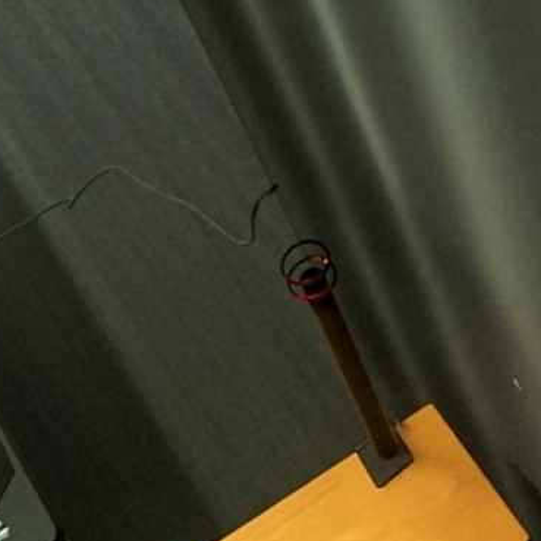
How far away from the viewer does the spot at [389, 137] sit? Close to 6.6 ft.
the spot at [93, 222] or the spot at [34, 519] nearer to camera Should be the spot at [34, 519].
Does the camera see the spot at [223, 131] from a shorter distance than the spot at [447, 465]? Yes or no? No.
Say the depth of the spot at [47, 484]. About 11.4 ft from the camera.
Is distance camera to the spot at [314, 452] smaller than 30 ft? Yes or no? Yes.
